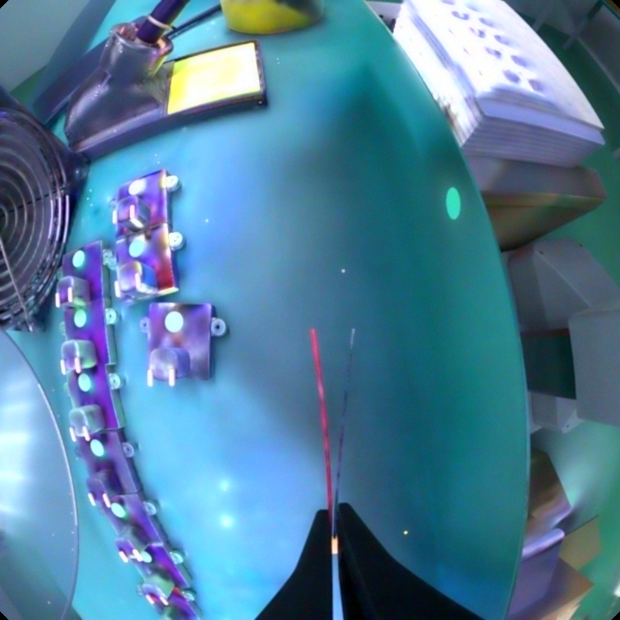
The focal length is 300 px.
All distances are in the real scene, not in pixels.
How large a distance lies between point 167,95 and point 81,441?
8.84 inches

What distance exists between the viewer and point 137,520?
122 millimetres

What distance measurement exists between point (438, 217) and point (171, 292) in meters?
0.151

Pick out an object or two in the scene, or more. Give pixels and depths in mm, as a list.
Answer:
- soldering station (94, 122): 137 mm
- module (178, 354): 121 mm

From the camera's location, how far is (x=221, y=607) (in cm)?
12.2

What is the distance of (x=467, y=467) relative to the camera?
5.33 inches

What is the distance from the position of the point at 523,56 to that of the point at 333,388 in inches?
22.35

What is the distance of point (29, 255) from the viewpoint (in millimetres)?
127

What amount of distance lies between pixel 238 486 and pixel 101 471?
81mm

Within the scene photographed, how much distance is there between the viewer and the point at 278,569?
127mm

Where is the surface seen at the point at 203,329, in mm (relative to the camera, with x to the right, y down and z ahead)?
(-50, 9, 135)

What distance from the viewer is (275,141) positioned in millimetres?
156

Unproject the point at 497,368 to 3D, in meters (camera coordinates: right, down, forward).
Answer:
(0.105, 0.033, 0.142)

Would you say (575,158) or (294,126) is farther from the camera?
(575,158)

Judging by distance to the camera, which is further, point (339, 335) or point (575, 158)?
point (575, 158)

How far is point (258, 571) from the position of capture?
0.127m

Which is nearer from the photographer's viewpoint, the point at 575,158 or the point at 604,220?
the point at 575,158

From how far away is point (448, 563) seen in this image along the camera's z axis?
127 mm
